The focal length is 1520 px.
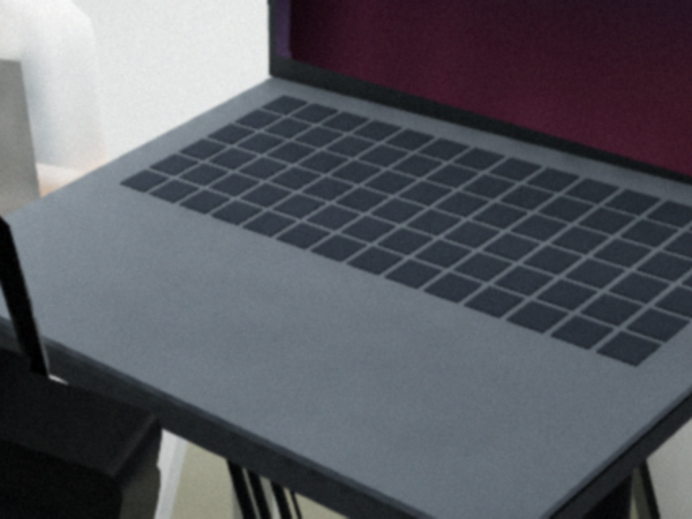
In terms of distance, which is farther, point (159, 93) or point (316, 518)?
point (316, 518)

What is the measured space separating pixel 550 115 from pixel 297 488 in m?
0.244

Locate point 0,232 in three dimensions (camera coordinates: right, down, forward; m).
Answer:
(-0.114, -0.009, 0.501)

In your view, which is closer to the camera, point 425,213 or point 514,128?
point 425,213

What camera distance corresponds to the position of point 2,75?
841 millimetres

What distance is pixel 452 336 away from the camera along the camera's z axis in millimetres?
586

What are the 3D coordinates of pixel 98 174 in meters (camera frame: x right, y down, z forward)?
(-0.120, -0.041, 0.739)

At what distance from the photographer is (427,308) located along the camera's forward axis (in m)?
0.605

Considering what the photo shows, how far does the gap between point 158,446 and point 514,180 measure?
10.19 inches

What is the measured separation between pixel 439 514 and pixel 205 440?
0.108 m

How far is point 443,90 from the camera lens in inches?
28.99

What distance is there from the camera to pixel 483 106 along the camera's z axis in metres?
0.723

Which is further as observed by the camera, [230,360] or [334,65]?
[334,65]

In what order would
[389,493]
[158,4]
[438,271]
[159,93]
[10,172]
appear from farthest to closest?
[158,4]
[159,93]
[10,172]
[438,271]
[389,493]

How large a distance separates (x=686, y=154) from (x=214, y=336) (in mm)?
220

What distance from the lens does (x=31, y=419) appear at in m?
0.468

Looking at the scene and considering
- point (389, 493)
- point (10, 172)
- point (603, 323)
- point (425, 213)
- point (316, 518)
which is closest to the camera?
point (389, 493)

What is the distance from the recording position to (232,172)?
72.3 cm

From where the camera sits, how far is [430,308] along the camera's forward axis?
60.4 centimetres

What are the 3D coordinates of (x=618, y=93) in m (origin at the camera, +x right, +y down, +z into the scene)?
(0.121, -0.074, 0.672)

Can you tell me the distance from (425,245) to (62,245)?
6.51 inches

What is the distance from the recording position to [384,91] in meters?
0.762
